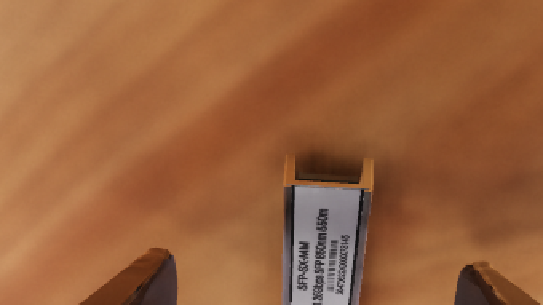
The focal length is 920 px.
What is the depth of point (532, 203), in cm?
14.9
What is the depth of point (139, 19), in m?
0.12
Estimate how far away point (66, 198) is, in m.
0.15
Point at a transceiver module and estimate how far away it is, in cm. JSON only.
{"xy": [310, 272], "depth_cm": 15.2}
